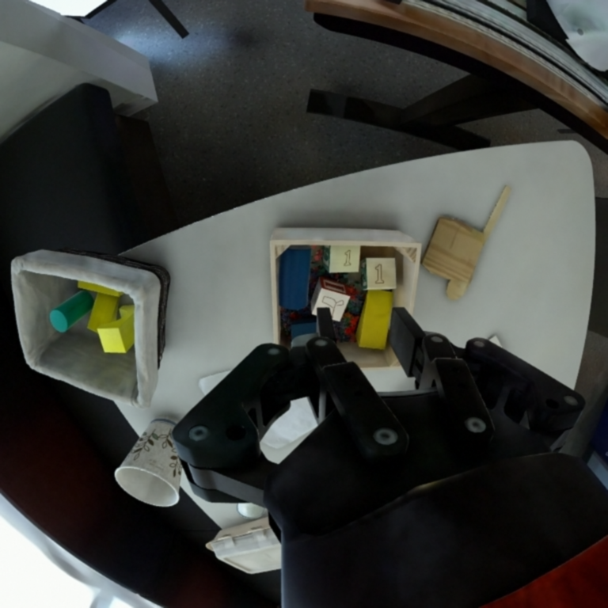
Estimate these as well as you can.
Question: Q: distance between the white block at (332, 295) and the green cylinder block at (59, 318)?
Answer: around 11.7 in

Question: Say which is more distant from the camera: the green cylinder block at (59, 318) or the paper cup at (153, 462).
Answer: the paper cup

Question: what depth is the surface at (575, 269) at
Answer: around 13.2 in

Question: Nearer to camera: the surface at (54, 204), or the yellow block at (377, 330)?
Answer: the yellow block at (377, 330)

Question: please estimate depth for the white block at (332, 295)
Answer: around 11.9 in

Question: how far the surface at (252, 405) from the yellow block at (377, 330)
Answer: around 9.9 in

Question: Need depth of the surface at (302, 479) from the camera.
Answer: around 2.6 in

